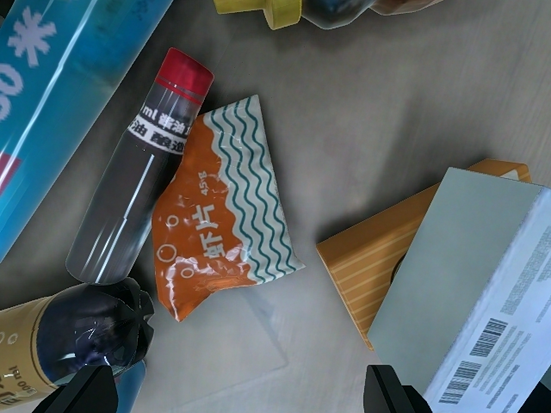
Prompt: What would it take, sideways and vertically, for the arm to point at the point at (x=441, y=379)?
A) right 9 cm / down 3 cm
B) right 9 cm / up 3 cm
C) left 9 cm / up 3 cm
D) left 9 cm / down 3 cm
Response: A

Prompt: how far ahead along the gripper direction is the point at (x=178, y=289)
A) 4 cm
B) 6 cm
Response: B

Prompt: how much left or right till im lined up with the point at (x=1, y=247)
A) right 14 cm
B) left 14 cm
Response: B

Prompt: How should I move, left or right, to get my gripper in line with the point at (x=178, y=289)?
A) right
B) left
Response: B

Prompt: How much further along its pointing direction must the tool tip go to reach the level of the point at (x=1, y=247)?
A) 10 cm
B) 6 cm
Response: B

